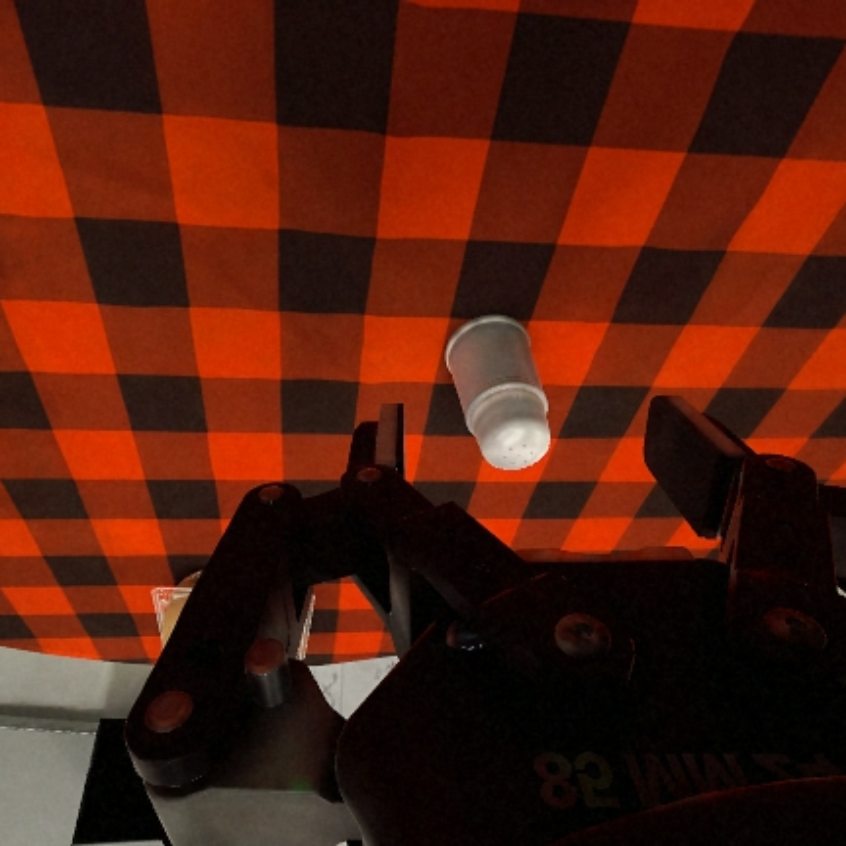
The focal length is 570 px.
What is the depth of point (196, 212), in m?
0.230
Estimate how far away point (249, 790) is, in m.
0.068
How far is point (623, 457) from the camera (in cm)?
35.4
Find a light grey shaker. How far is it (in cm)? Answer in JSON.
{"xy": [498, 351], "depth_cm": 25.6}
